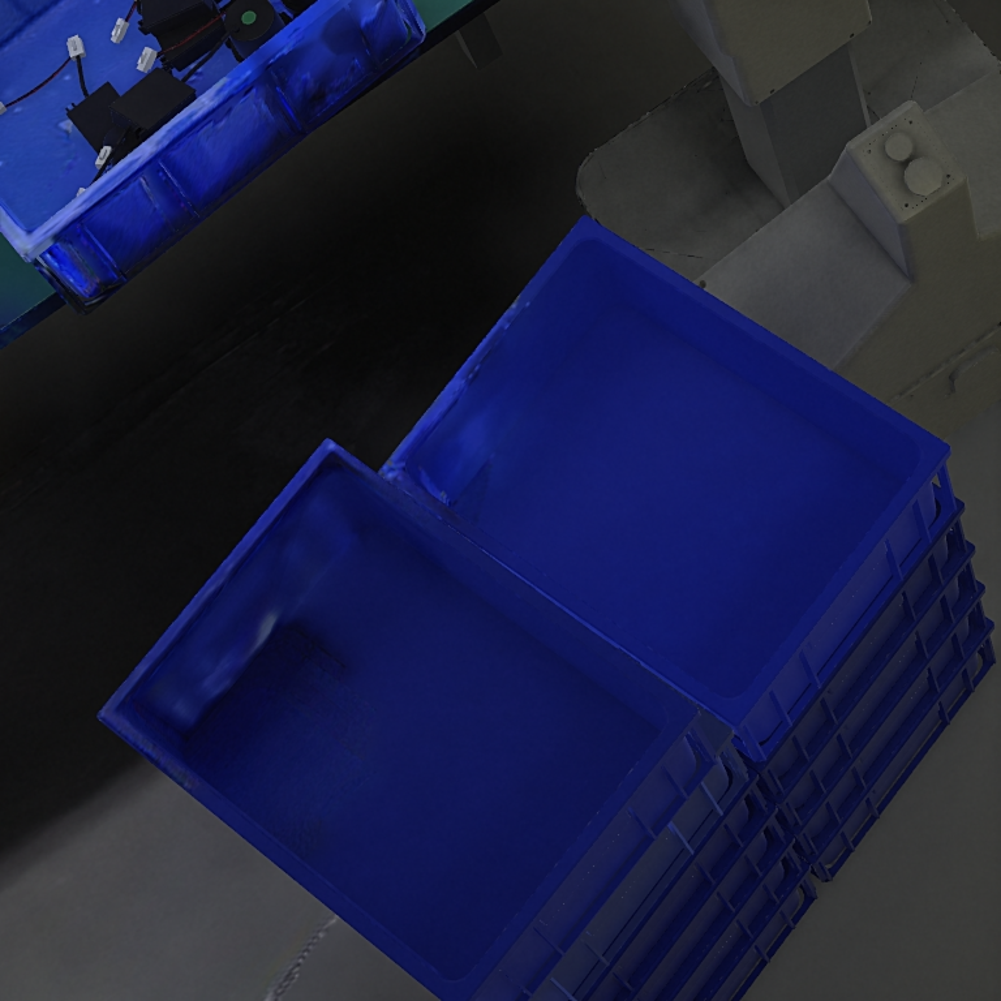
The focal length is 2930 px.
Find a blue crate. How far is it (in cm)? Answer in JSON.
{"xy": [486, 759], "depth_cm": 286.1}
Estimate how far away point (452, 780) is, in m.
2.86
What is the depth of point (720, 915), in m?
3.19
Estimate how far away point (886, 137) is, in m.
3.04
